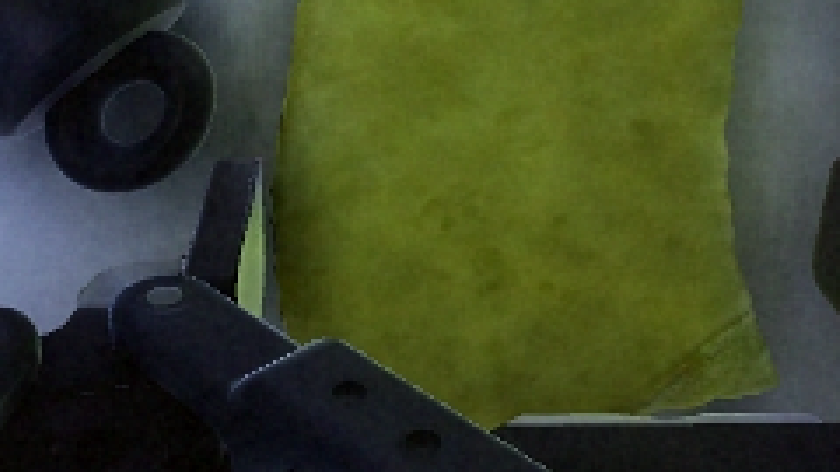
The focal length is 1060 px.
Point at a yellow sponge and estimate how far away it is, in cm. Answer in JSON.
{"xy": [540, 263], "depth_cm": 15.9}
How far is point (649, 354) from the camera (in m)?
0.16
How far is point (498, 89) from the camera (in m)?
0.16
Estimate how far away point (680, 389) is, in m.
0.16
